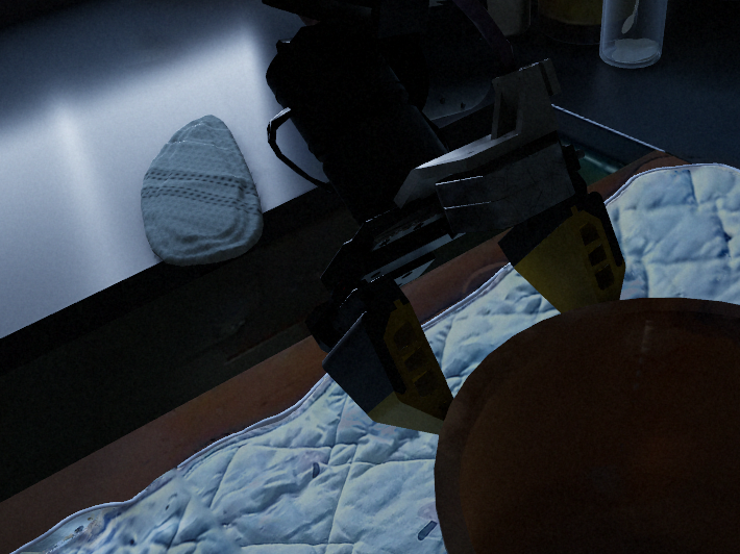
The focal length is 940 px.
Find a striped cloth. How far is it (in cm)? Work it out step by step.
Pixel: (207, 227)
Endpoints: (141, 216), (251, 174)
Size in the image = sqrt((251 - 141)**2 + (216 - 174)**2) = 118 px
Real size ~ 11.5 cm
Distance = focal length * real size / size in the image = 940 * 11.5 / 118 = 91.6 cm
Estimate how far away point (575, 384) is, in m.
0.468
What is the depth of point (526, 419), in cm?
46.3
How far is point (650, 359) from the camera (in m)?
0.466
